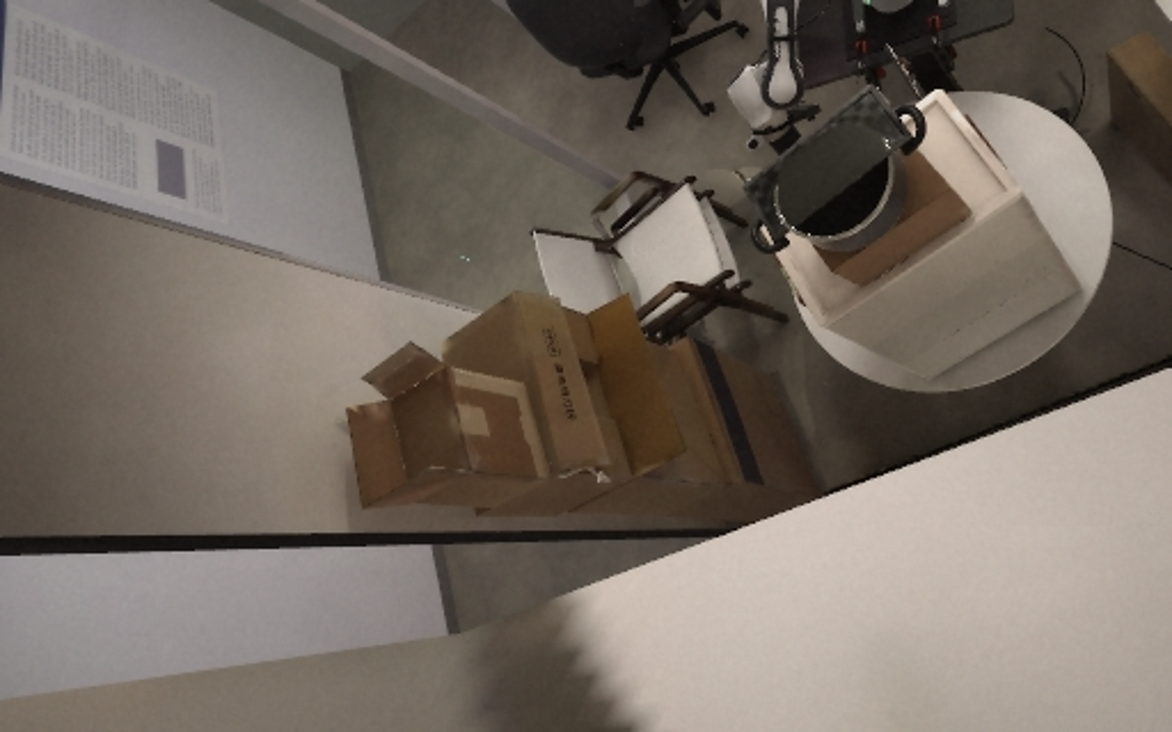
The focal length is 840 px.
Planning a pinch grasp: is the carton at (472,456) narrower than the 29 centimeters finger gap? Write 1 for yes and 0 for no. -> 0
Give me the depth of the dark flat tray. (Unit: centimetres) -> 156 centimeters
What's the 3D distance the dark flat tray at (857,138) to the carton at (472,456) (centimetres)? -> 105 centimeters
